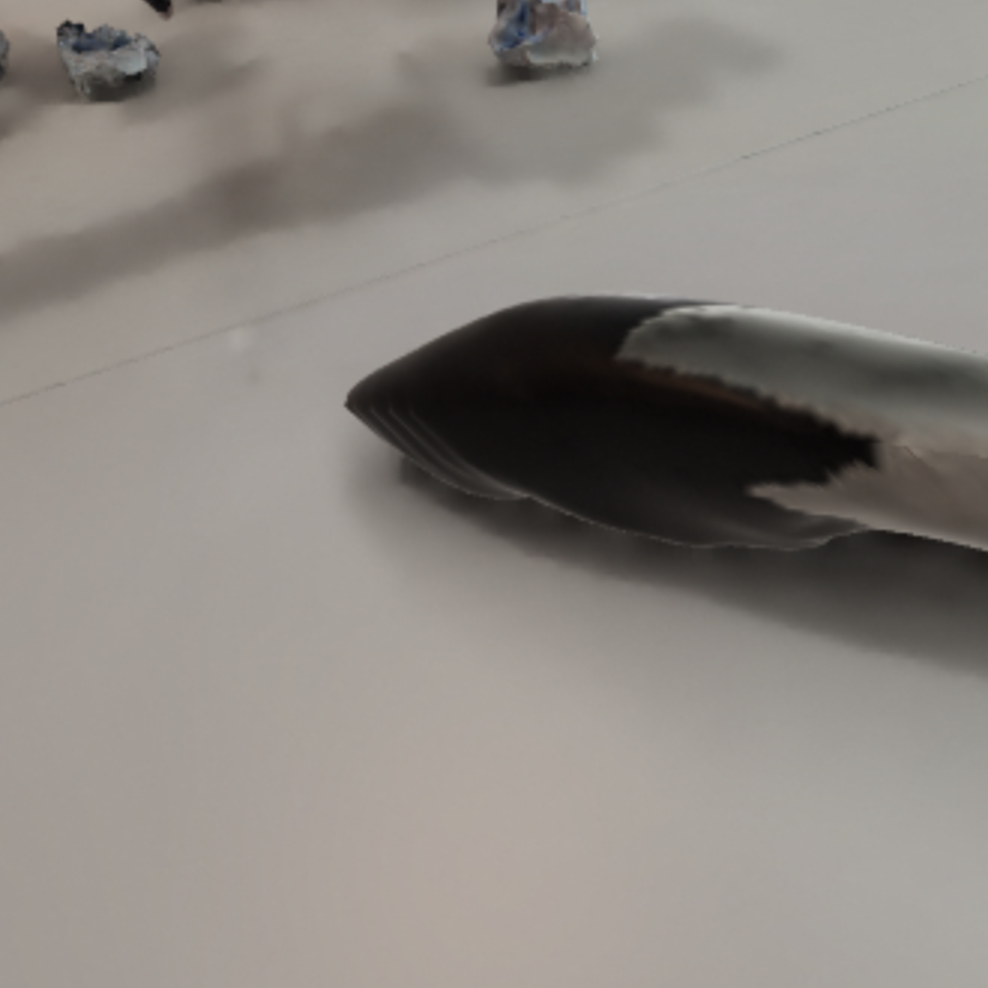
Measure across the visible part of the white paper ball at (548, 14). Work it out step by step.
True size ≈ 3.6 cm
Opposite edges: (497, 14), (586, 14)
Size in pixels = 586 - 497 = 89 px
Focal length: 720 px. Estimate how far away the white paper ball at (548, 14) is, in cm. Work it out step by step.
Distance = focal length × true size / size in pixels = 720 × 3.6 / 89 = 29.1 cm
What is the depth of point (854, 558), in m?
0.12
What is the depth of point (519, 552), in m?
0.12
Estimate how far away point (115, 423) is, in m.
0.17
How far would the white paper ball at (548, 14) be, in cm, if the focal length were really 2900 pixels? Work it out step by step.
Distance = focal length × true size / size in pixels = 2900 × 3.6 / 89 = 117.3 cm
